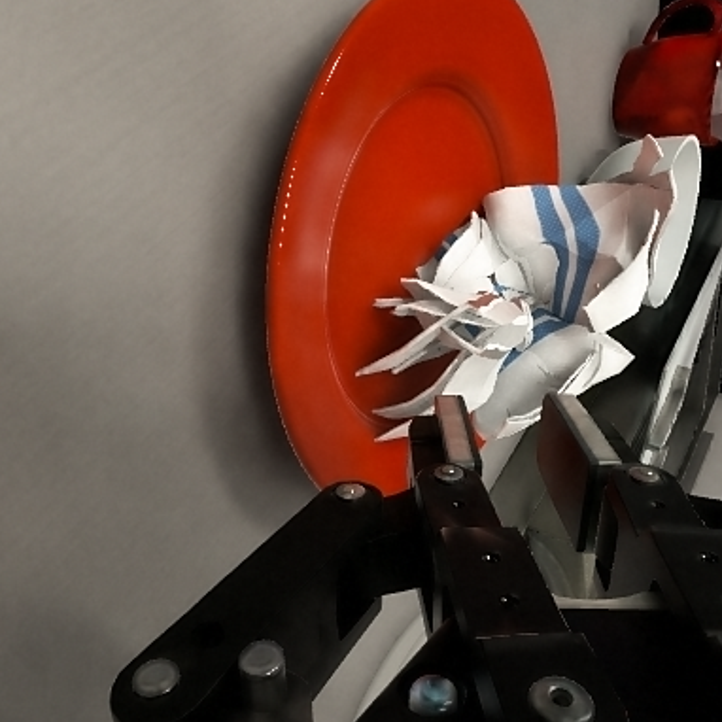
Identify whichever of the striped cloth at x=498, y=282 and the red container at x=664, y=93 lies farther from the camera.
the red container
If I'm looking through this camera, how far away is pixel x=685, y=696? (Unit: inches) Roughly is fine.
approximately 3 inches
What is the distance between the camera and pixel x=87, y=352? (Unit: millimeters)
approximately 217 millimeters
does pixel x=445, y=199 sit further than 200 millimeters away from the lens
yes
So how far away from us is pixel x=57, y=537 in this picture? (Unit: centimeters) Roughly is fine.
approximately 22 centimeters
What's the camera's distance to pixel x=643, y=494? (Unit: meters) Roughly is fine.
approximately 0.12 meters
